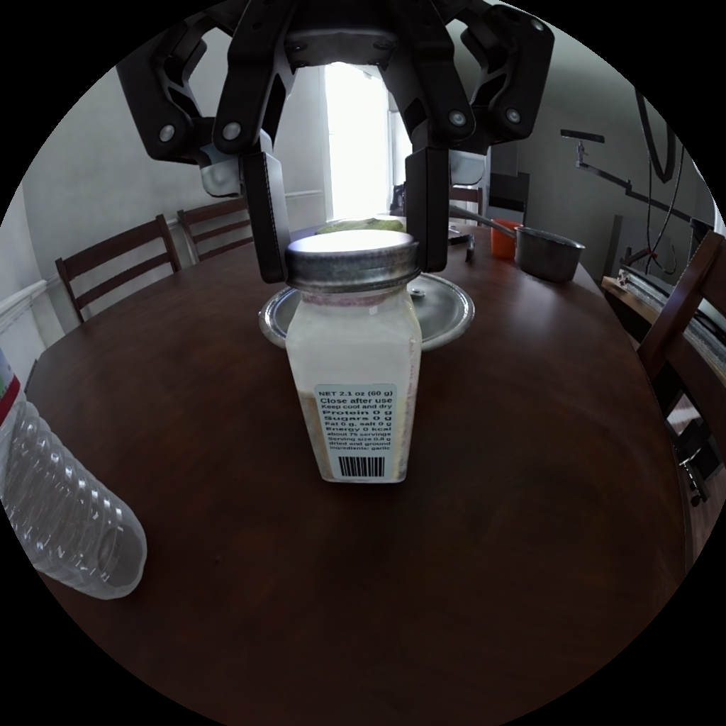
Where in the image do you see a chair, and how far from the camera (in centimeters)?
(155,227), 63.8 centimeters

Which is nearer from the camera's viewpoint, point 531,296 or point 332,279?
point 332,279

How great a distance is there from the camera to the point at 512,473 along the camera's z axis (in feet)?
0.42

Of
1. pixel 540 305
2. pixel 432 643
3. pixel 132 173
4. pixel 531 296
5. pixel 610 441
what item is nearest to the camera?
pixel 432 643

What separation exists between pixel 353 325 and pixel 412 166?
0.171 feet

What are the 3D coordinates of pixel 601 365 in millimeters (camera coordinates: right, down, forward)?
(250, 3, 201)

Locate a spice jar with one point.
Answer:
(343, 388)

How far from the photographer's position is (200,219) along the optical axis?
3.158 feet

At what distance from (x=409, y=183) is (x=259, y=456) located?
15.7 centimetres

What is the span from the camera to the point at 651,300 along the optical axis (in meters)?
0.32

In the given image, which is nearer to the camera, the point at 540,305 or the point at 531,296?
the point at 540,305

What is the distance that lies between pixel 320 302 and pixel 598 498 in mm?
184

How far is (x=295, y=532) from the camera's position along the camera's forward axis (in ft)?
0.36

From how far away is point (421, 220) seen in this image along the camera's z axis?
0.220 ft

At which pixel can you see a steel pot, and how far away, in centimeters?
[534,245], 38.1 centimeters

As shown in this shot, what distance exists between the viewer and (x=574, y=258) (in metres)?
0.35

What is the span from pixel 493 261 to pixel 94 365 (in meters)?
0.73

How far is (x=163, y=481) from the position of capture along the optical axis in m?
0.12

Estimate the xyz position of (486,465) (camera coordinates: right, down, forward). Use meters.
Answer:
(0.071, 0.059, 0.135)

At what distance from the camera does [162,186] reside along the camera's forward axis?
77.9 cm
